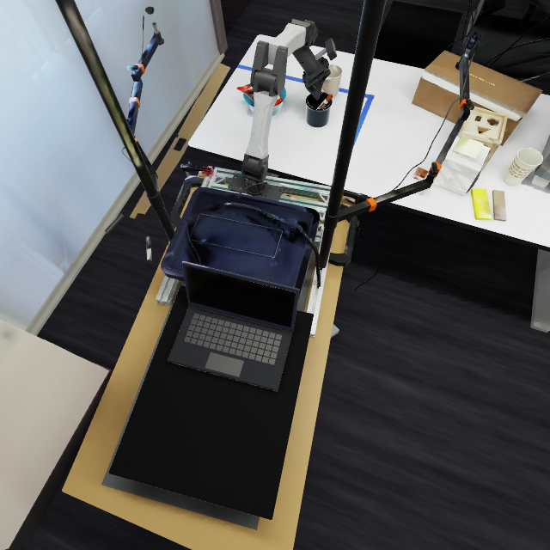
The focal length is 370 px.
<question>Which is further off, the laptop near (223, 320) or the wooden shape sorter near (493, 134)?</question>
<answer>the wooden shape sorter</answer>
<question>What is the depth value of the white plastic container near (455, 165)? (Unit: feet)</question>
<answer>4.1 feet</answer>
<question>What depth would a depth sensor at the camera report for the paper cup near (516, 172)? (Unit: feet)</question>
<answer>4.3 feet</answer>
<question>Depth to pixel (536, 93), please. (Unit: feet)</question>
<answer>4.5 feet</answer>
